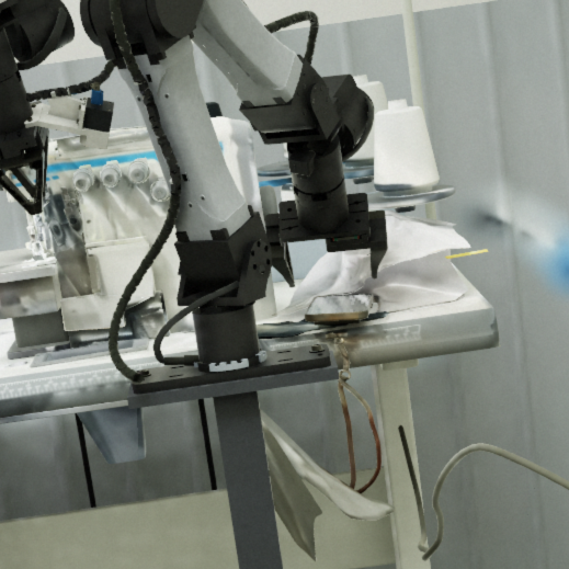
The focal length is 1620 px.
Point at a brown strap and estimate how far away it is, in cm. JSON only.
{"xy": [378, 462], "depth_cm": 183.2}
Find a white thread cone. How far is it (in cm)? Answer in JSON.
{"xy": [396, 140], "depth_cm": 197.6}
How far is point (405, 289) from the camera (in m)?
1.950
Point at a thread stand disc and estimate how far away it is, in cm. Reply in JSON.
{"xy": [442, 190], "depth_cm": 200.7}
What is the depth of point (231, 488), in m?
1.645
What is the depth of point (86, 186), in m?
1.890
